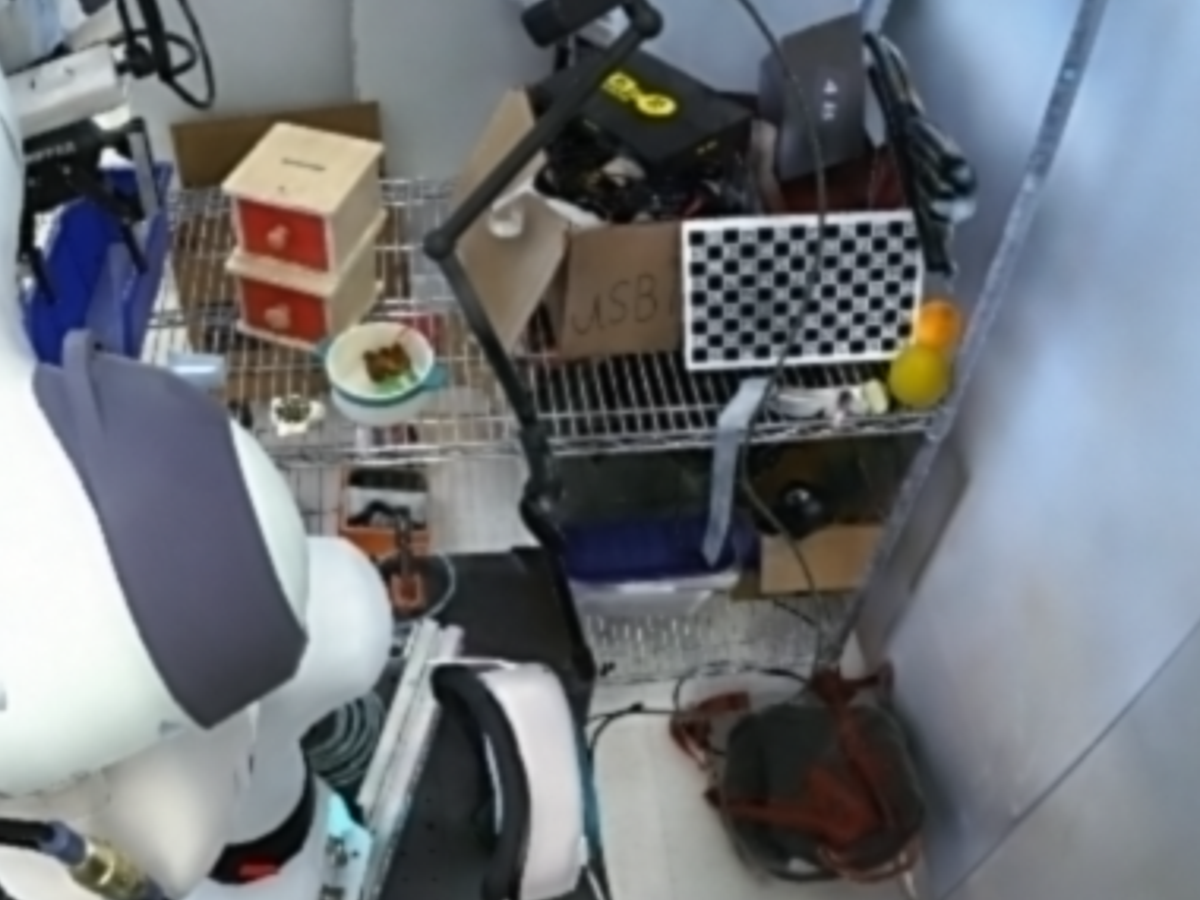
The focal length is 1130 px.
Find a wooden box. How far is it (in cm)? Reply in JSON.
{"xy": [317, 175], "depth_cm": 131.4}
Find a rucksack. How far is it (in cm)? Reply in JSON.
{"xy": [828, 822], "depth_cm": 151.7}
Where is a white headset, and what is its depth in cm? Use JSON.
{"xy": [503, 702], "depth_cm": 86.5}
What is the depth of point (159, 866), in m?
0.34
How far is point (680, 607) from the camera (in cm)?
178.7
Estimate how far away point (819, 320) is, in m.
1.34
